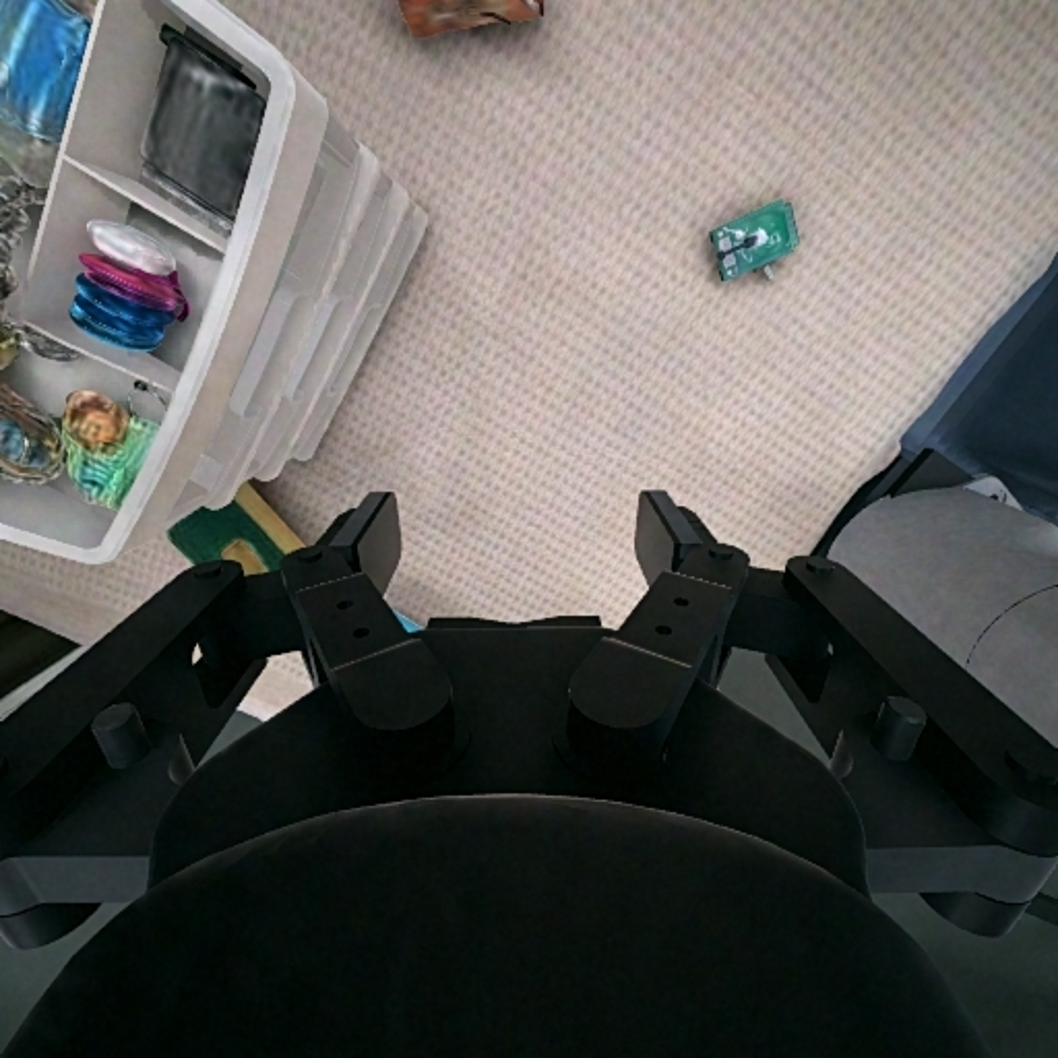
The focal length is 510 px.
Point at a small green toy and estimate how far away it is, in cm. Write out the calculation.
Pixel: (769, 228)
Edge pixels: (719, 264), (797, 229)
Span in pixels = √((797 − 719)² + (264 − 229)²) = 85 px
True span ≈ 5.5 cm
Distance = focal length × true span / span in pixels = 510 × 5.5 / 85 = 33.0 cm
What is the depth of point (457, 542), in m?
0.453
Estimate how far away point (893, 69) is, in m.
0.331
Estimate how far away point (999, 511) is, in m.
0.379
